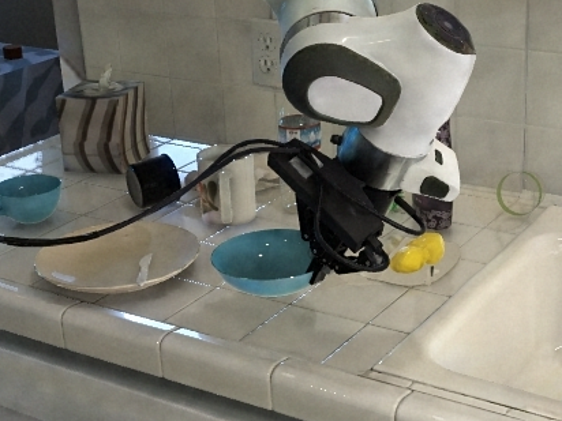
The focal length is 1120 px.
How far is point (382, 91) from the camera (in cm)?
102.9
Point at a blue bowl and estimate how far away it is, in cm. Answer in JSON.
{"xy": [253, 259], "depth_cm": 135.8}
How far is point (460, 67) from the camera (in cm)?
103.6
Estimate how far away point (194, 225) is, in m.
1.64
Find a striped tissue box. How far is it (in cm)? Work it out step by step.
Location: (104, 117)
Edges: (60, 132), (147, 124)
Size in pixels = sqrt((147 - 60)**2 + (132 - 124)**2) = 87 px
Physical size ~ 15.0 cm
Distance = focal length * physical size / size in pixels = 1120 * 15.0 / 87 = 193.1 cm
